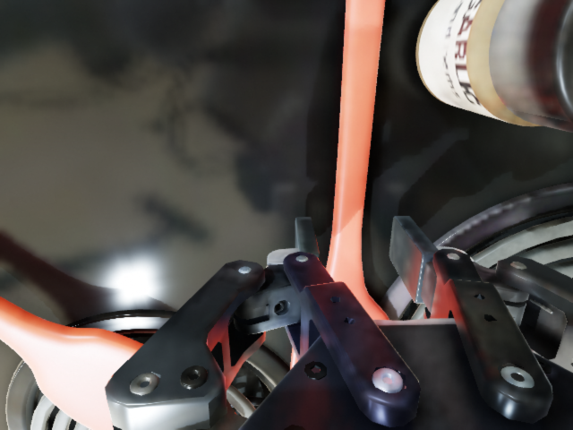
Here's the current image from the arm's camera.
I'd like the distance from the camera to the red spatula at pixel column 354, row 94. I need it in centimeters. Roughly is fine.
About 14 cm from the camera.
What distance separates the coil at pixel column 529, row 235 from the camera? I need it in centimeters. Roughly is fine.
Approximately 17 cm.
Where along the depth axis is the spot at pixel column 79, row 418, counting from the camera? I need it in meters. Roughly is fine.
Estimated at 0.20 m.
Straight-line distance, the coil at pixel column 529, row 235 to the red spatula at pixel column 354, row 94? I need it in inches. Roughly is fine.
4 in or so.
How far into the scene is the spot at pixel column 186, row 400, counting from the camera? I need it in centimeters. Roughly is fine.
Around 7 cm.
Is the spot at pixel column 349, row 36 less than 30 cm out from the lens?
yes
